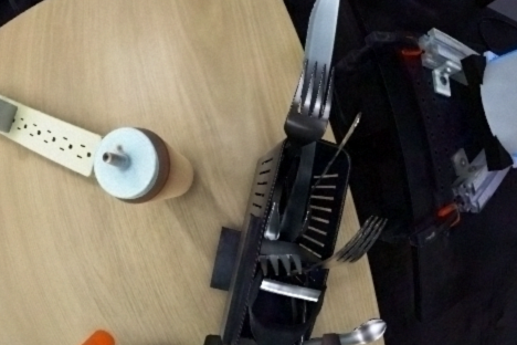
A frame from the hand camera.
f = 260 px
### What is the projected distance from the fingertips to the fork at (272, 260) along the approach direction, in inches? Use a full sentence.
In the gripper's forward direction, the gap from the tips to the fork at (272, 260) measures 1.8 in.

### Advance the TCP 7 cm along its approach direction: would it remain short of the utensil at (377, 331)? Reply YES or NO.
NO.

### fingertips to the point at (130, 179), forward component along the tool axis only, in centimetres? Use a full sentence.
Along where the gripper points, the separation between its tips and the point at (130, 179) is 4.6 cm.

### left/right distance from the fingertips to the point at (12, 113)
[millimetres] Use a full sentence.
Laterally, the point at (12, 113) lies away from the gripper tips by 333 mm left.

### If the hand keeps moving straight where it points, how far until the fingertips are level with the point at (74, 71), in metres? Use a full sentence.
To be level with the point at (74, 71), the gripper must still advance 0.208 m.

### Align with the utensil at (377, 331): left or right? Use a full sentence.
The utensil at (377, 331) is positioned to the gripper's right.

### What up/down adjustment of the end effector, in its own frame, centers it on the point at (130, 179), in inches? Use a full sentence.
In gripper coordinates, the vertical correction needed to align with the point at (130, 179) is 2.5 in up.

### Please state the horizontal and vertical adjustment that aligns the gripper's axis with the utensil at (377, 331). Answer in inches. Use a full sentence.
The in-plane displacement from the gripper axis to the utensil at (377, 331) amounts to 2.9 in right and 1.9 in down.

